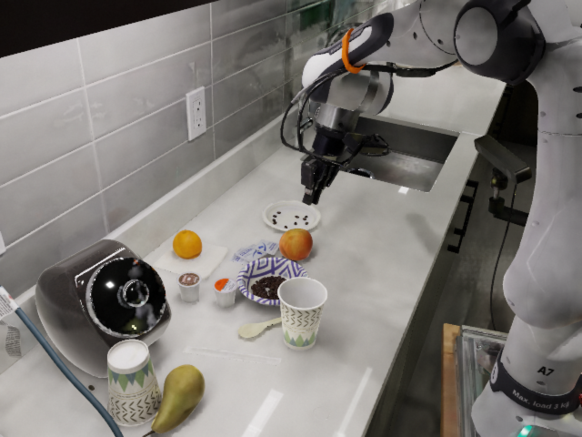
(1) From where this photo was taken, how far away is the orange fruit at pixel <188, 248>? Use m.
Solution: 1.16 meters
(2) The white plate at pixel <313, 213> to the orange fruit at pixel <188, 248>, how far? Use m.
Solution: 0.36 meters
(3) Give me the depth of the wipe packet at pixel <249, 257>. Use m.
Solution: 1.19 meters
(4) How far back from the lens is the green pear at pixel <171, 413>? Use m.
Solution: 0.80 meters
